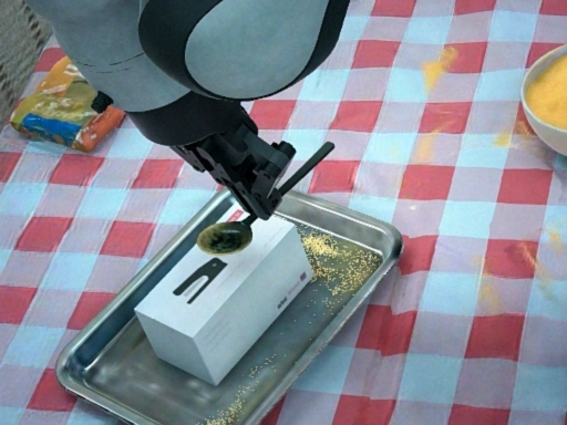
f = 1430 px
estimated depth of the spoon at <218, 245> (mm) ... 990
camera range to the white box at <241, 300> (mm) ... 1042
the surface at <309, 421> camera range (mm) ... 1010
the surface at <163, 192> distance from viewpoint (mm) ... 1217
camera-to-surface at <418, 184> distance (mm) ... 1155
farther target (the surface at <144, 164>, the surface at <384, 343>) ... surface at <144, 164>
